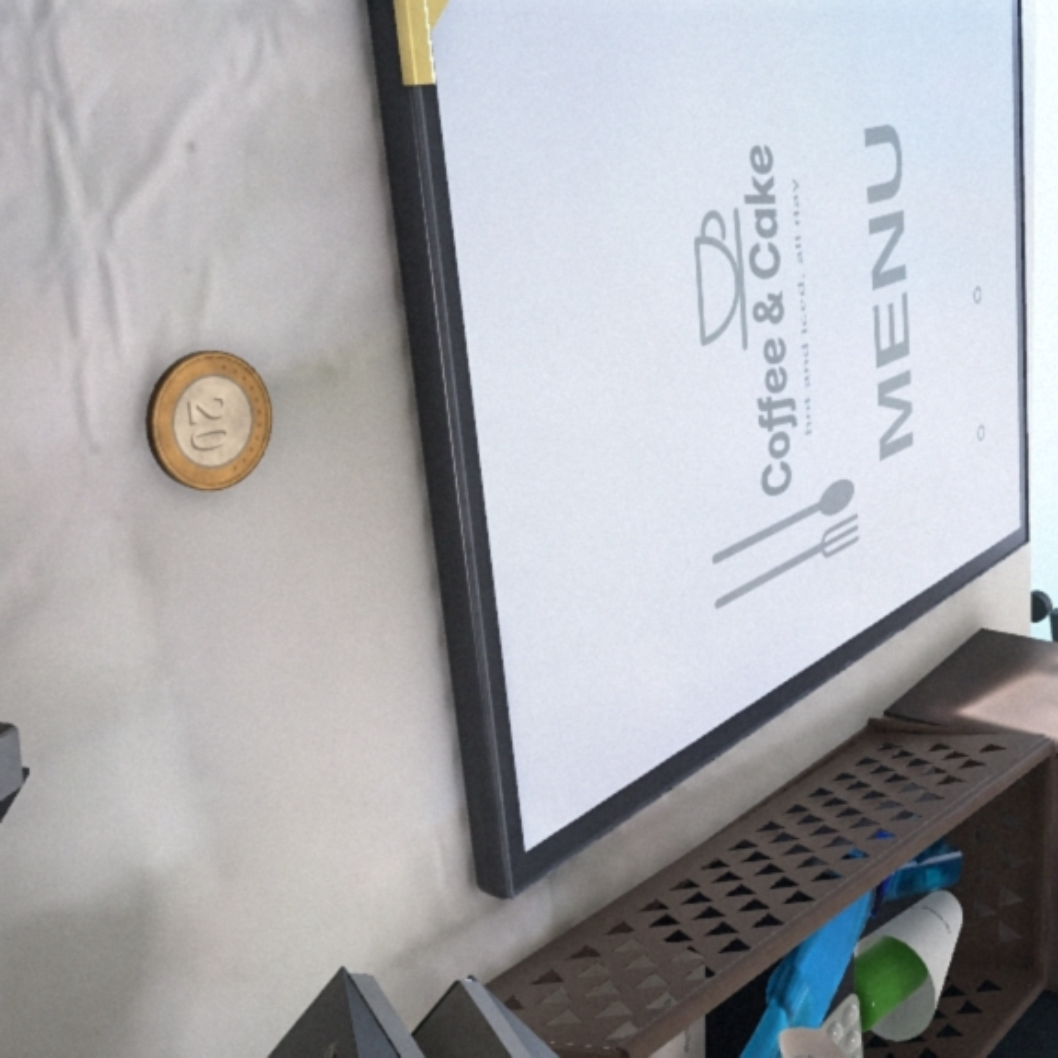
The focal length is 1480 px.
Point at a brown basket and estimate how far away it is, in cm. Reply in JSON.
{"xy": [974, 961], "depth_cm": 57.9}
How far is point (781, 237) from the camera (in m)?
0.46
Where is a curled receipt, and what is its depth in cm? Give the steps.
Pixel: (816, 1047)
Opposite edges: (778, 1042), (833, 1042)
Size in pixels = 833 - 778 = 55 px
Real size ≈ 1.5 cm
Distance from the camera = focal length · real size / size in pixels = 1480 · 1.5 / 55 = 40.4 cm
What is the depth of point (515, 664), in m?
0.39
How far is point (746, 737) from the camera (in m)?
0.48
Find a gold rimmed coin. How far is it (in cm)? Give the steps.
Pixel: (191, 405)
Opposite edges: (208, 351), (208, 490)
Size in pixels = 490 - 351 = 139 px
Real size ≈ 2.9 cm
Distance from the camera = focal length · real size / size in pixels = 1480 · 2.9 / 139 = 30.9 cm
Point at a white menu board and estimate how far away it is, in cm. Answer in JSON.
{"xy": [746, 237], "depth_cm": 44.1}
